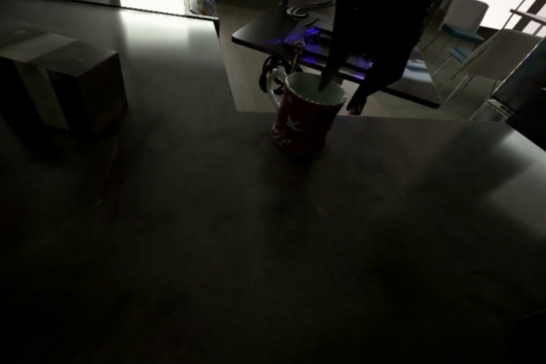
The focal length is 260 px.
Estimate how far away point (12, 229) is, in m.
0.241
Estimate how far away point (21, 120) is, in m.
0.338
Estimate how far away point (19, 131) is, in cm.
32.5
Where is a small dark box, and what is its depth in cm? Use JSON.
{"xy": [60, 92], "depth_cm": 29.9}
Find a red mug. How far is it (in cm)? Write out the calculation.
Location: (306, 135)
Endpoints: (280, 146), (314, 73)
Size in the image = √((314 - 280)² + (146 - 73)²) = 81 px
True size ≈ 12.7 cm
Distance from the camera = focal length · true size / size in the image = 260 · 12.7 / 81 = 40.8 cm
